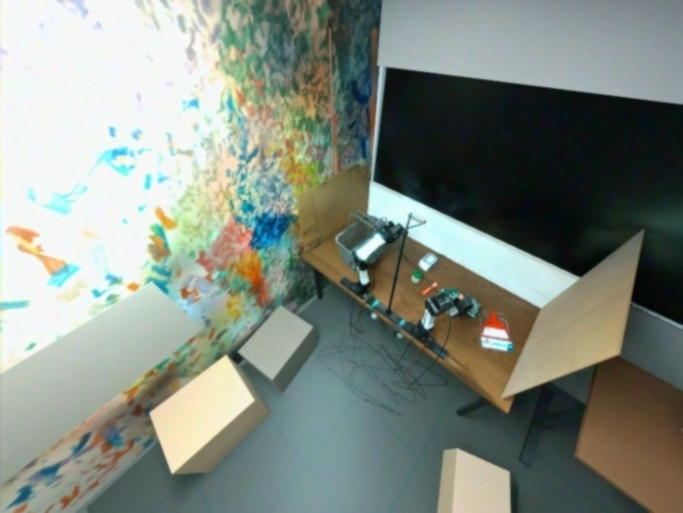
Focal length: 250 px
Input: Range to point (x=198, y=411)? (Unit: feet)
Output: ~5.3 feet
Input: Of point (x=397, y=414) and point (x=653, y=451), which lies nearer to the camera?
Output: Point (x=653, y=451)
Input: Could you estimate how far point (x=457, y=280) is from the camera? (Unit: feet)
Output: ~6.5 feet
